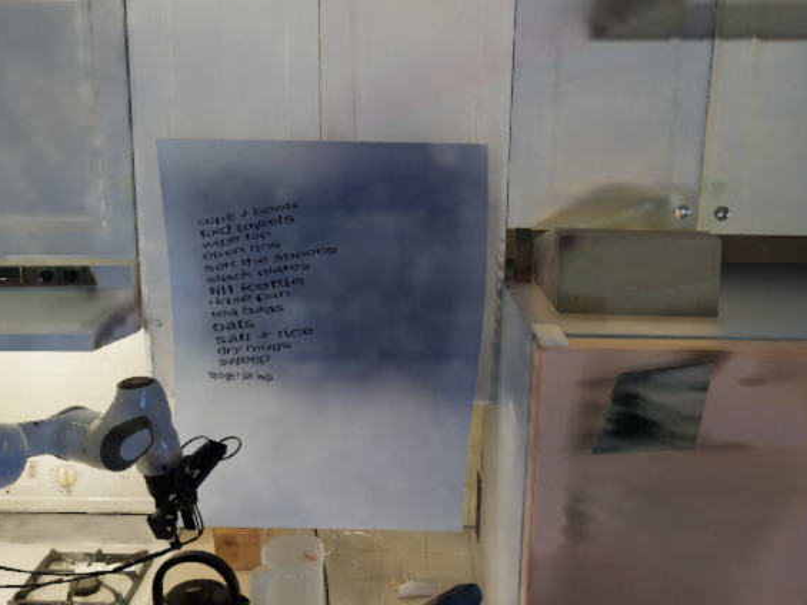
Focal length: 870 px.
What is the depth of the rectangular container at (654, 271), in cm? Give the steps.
Real size: about 14.7 cm
Edge pixels: (625, 315), (627, 229)
Size in pixels = sqrt((627 - 625)^2 + (315 - 229)^2) = 86 px
Depth = focal length * real size / size in pixels = 870 * 14.7 / 86 = 148.7 cm
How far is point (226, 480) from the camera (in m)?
1.847
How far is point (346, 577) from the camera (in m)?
2.018
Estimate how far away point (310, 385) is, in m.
1.837
